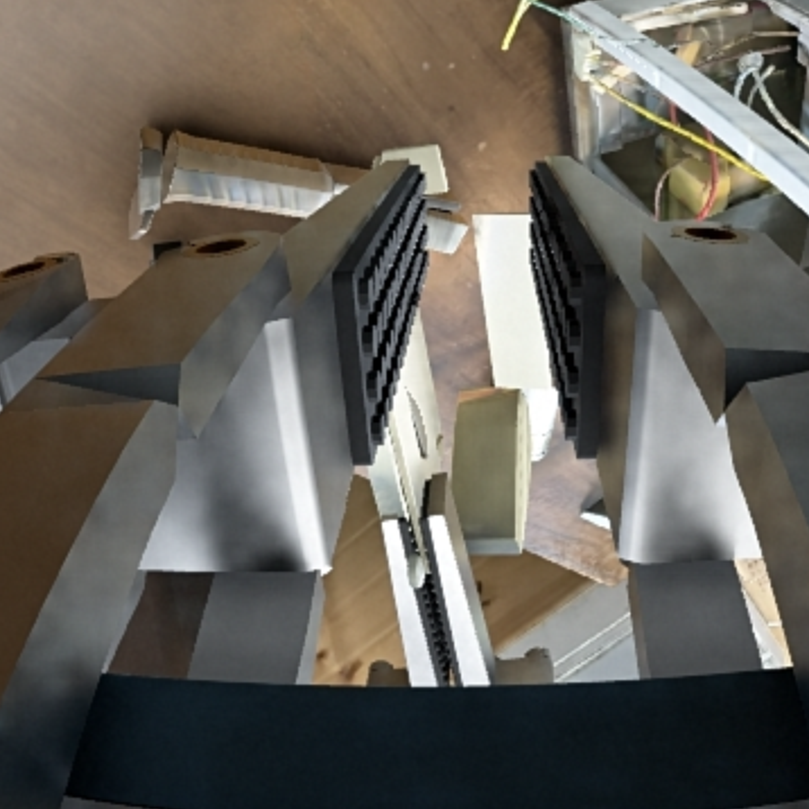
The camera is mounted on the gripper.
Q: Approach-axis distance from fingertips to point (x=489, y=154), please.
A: 30.5cm.
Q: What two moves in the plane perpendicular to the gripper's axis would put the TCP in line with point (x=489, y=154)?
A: 0.3cm right, 2.6cm down.
